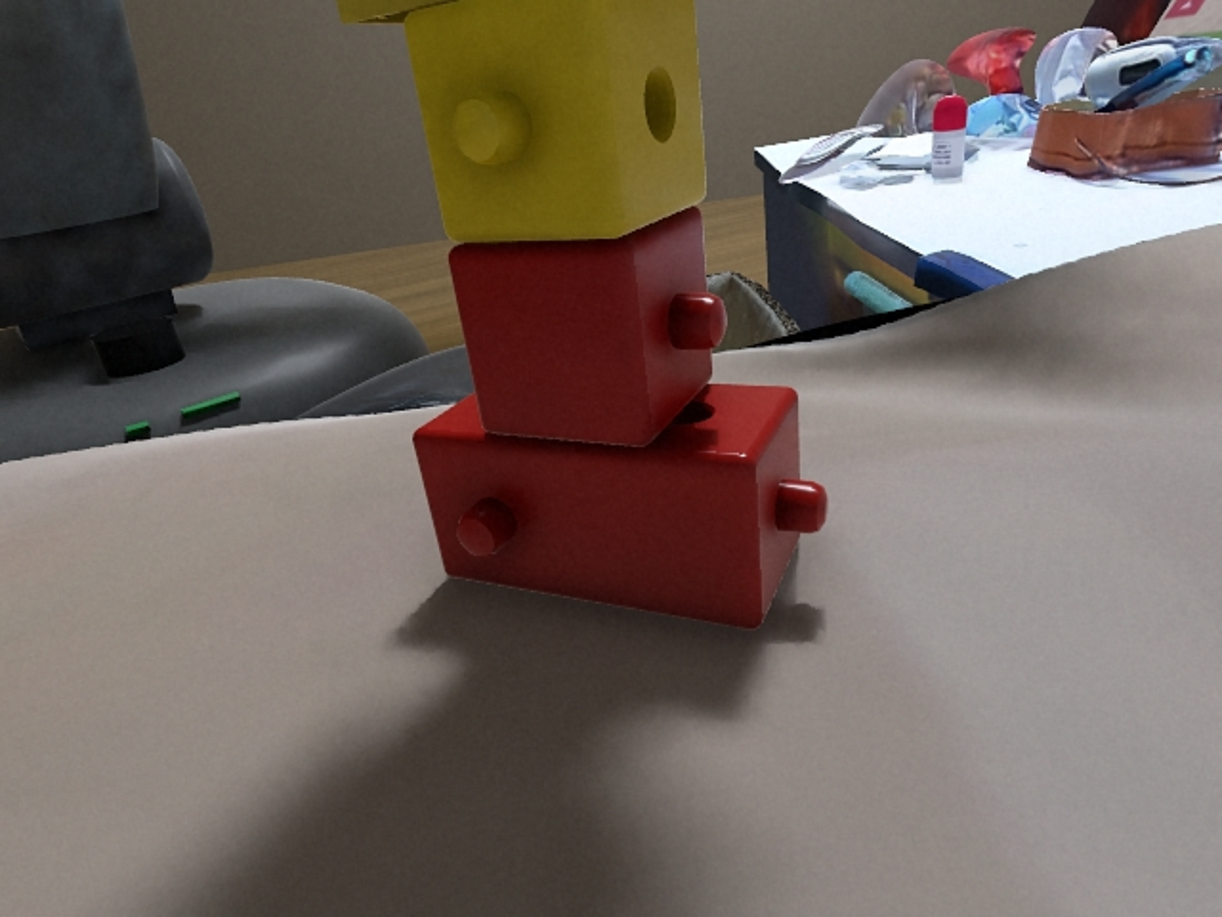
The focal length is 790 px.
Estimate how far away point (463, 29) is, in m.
0.12
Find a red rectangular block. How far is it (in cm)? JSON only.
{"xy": [671, 520], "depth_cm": 13.7}
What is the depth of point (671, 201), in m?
0.13
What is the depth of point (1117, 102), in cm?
77.3
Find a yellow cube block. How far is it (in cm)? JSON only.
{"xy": [590, 104], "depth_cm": 11.1}
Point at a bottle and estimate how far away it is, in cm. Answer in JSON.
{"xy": [942, 121], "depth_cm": 86.1}
